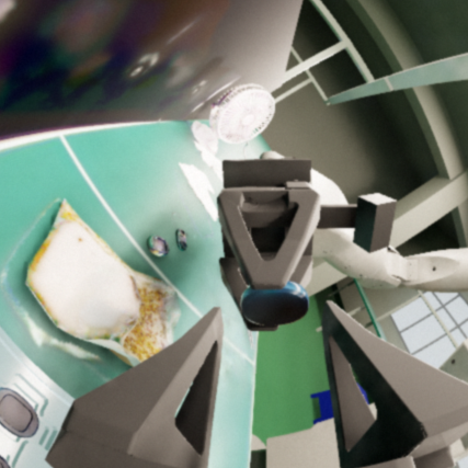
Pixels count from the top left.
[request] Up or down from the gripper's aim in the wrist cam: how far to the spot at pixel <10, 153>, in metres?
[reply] Should be 0.080 m up.
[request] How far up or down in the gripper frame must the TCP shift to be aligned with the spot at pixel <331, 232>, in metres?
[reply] Shift 0.064 m down.
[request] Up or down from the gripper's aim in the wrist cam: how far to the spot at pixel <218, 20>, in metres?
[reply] Should be 0.200 m up.
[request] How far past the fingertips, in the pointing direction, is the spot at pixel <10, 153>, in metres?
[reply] That'd be 0.063 m.
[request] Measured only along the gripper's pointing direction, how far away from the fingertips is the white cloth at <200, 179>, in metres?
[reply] The white cloth at <200, 179> is 0.405 m ahead.
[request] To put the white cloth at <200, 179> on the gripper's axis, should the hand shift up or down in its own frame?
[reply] Go down.
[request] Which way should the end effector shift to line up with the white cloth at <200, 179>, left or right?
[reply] Easy: left.
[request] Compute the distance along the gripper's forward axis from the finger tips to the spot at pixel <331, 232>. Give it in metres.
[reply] Close to 0.214 m.
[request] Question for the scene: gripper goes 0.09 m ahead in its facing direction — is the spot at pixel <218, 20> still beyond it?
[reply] yes
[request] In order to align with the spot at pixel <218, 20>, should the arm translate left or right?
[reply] Left, judging by the image.
